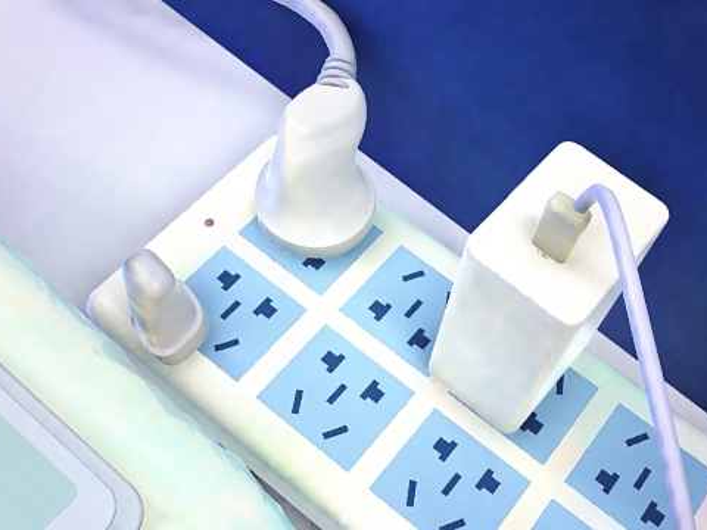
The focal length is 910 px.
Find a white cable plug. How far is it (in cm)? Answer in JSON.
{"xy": [561, 243], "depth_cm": 19.6}
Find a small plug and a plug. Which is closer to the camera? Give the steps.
Small plug: at (152, 311), depth ≈ 23.4 cm
Plug: at (320, 142), depth ≈ 26.3 cm
Depths: 23.4 < 26.3
Closer to the camera: small plug
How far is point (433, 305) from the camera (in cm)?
27.7
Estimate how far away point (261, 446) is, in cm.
25.1
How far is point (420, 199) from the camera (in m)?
0.33
